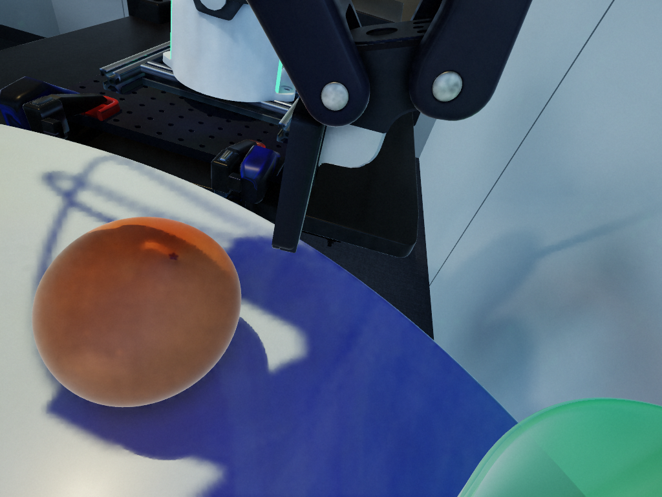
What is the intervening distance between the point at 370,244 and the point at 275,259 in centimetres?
18.3

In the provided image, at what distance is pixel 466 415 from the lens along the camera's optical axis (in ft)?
0.563

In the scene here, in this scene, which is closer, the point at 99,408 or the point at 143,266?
the point at 143,266

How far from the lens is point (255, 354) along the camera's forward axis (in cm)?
17.0

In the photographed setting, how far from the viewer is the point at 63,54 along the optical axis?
1.684 ft

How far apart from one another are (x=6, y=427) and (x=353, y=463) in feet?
0.432

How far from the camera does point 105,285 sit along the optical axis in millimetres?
102

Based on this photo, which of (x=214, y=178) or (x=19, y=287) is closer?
(x=19, y=287)

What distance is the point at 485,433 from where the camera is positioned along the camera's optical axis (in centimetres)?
16.7

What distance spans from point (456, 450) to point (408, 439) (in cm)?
2.3

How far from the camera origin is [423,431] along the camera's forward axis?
6.34 inches

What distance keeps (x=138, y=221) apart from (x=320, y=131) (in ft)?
0.276

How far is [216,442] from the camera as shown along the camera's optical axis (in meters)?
0.139

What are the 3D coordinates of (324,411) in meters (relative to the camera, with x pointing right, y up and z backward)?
(-0.003, -0.074, -0.158)

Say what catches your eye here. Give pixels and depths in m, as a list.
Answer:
- orange [114, 289]: 0.102 m

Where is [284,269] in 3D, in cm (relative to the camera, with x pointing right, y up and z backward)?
(-2.8, -1.3, -21.3)

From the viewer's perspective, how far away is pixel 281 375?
0.165 meters

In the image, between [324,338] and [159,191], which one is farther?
[159,191]
